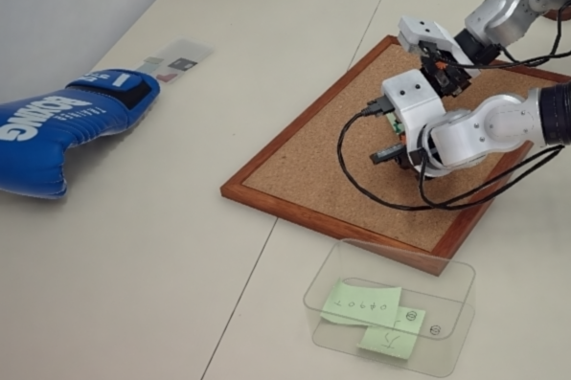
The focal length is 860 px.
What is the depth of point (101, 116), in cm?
108.6
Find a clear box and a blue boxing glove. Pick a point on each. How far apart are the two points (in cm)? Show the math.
Clear box: pixel (444, 329), depth ≈ 84.5 cm
Blue boxing glove: pixel (39, 154), depth ≈ 99.3 cm
Difference in the image plane ≈ 48.2 cm
Depth difference = 99.3 - 84.5 = 14.8 cm
Straight-line distance = sqrt(difference in the image plane^2 + depth difference^2) = sqrt(48.2^2 + 14.8^2) = 50.4 cm
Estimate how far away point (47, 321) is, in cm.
90.4
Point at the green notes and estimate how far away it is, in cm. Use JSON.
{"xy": [399, 323], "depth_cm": 85.5}
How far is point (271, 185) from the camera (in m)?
1.037
